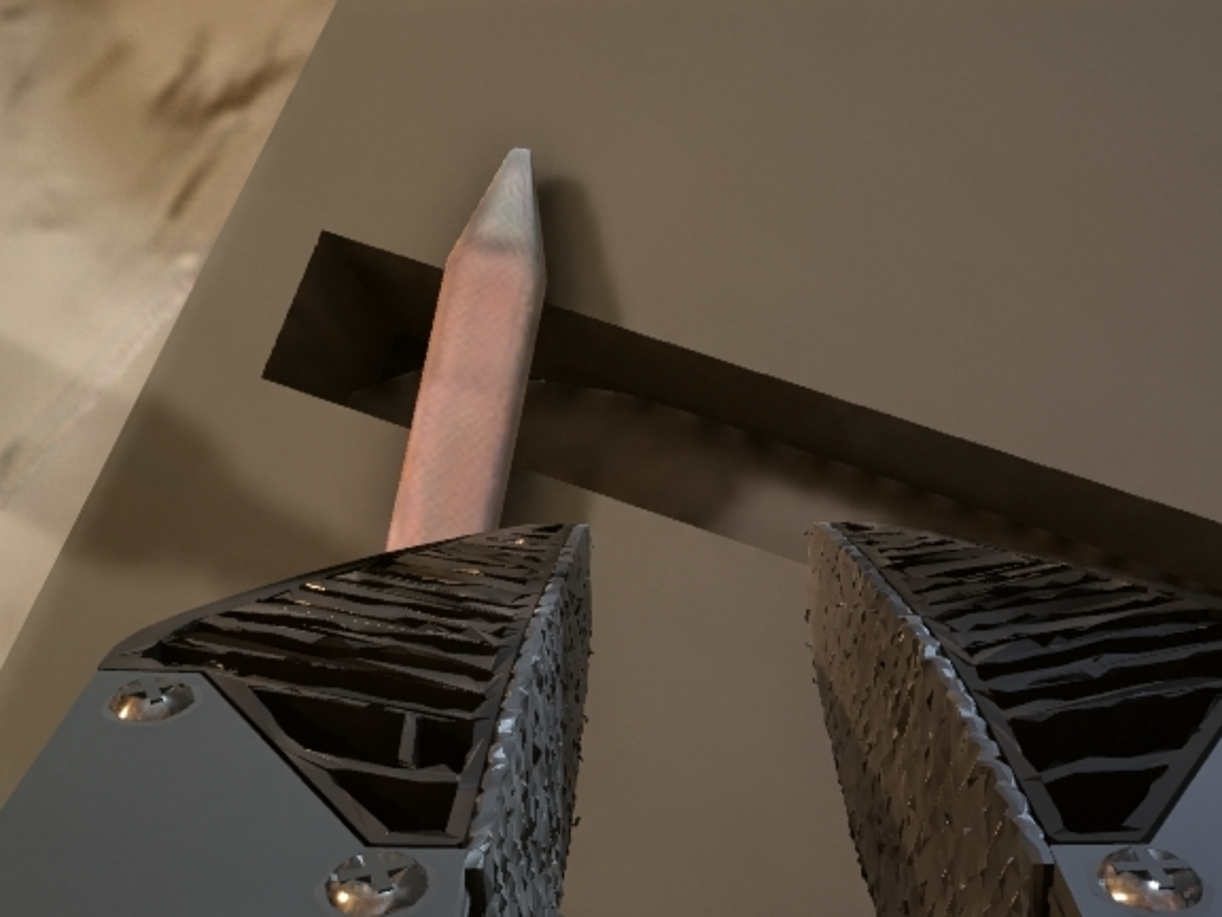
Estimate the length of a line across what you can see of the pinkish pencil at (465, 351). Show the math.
Real span: about 1.7 cm
Endpoints: (428, 344), (530, 365)
Span in pixels = sqrt((530 - 428)^2 + (365 - 344)^2) = 104 px
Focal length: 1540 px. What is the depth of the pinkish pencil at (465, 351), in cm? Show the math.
Depth = focal length * real span / span in pixels = 1540 * 1.7 / 104 = 25.2 cm
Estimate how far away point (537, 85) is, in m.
0.267
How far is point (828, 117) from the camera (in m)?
0.262
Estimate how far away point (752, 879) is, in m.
0.236
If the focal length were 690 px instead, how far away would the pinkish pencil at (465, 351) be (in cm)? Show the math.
Depth = focal length * real span / span in pixels = 690 * 1.7 / 104 = 11.3 cm
